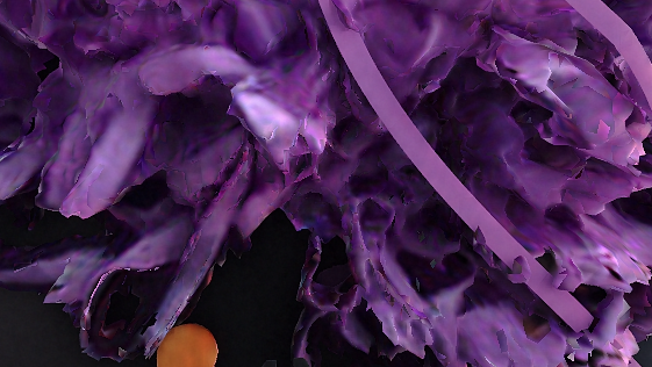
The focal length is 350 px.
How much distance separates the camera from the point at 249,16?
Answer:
4.0 inches.
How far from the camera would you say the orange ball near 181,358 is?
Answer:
4.9 inches.
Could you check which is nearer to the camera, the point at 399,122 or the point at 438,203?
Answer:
The point at 399,122.
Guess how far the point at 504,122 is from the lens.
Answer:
5.1 inches.
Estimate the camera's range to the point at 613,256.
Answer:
4.9 inches.
